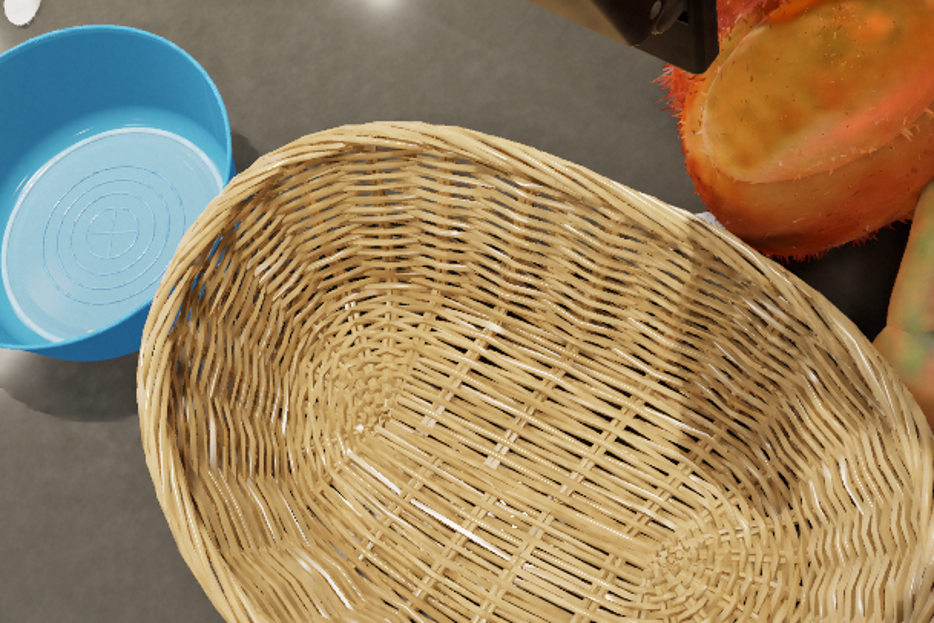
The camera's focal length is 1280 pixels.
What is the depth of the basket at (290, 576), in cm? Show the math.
Real span ≈ 19.9 cm
Opposite edges: (138, 382), (903, 382)
Apparent span = 903 - 138 = 765 px
Depth = focal length · real span / apparent span = 1280 · 19.9 / 765 = 33.3 cm
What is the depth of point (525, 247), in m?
0.384
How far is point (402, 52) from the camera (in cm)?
46.5
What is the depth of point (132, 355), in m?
0.438
